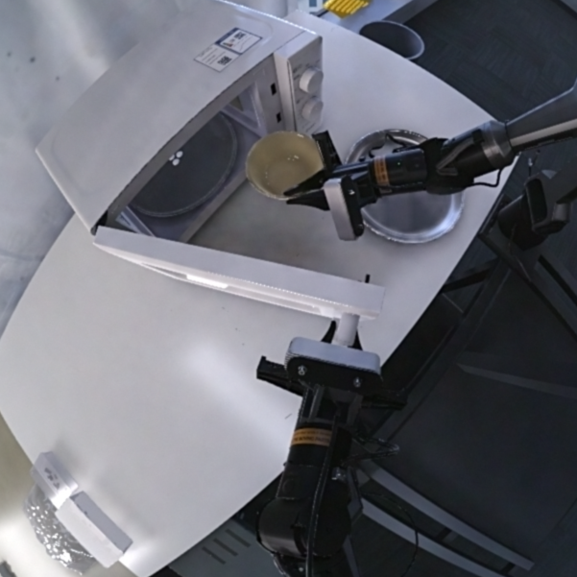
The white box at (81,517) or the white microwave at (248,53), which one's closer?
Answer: the white microwave
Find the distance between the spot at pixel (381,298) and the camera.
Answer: about 30.0 cm
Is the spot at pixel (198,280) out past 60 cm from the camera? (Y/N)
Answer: N
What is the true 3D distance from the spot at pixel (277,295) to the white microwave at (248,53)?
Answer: about 34.8 cm
